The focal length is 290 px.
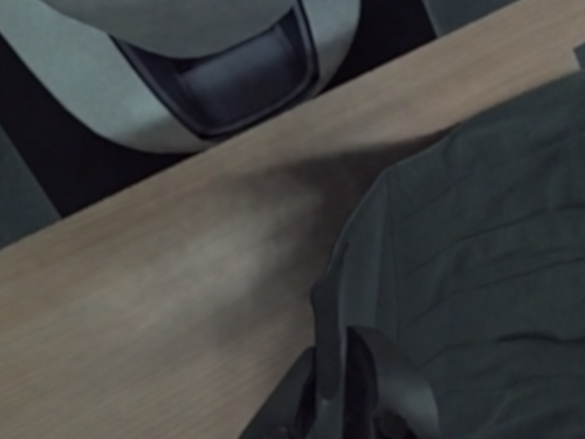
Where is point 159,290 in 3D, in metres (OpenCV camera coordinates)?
(-0.107, 0.050, 0.273)

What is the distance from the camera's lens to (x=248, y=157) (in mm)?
246

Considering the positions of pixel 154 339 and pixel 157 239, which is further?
pixel 154 339

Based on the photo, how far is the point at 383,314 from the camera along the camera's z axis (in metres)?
0.243

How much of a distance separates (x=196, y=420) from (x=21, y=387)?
13.9 cm

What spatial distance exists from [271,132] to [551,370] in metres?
0.393

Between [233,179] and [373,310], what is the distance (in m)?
0.151

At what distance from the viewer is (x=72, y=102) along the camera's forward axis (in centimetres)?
47.8

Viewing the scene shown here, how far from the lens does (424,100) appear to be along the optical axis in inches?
9.50

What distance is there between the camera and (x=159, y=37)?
194 mm

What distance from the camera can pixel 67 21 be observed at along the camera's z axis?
1.370 ft

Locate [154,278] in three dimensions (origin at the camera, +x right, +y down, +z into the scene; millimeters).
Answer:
(-110, 40, 270)

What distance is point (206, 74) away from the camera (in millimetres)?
567

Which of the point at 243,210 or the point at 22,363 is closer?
the point at 243,210

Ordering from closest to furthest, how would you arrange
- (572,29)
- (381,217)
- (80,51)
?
1. (381,217)
2. (572,29)
3. (80,51)

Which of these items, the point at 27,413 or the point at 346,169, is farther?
the point at 27,413

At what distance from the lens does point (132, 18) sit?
160 mm

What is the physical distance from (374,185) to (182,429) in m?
0.277

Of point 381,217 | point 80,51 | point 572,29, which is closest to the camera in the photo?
point 381,217

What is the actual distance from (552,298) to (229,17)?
1.364ft

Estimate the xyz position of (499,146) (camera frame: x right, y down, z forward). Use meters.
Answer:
(0.205, -0.075, 0.254)

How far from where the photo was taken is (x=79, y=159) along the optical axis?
0.804 metres

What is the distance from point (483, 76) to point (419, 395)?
0.280 m
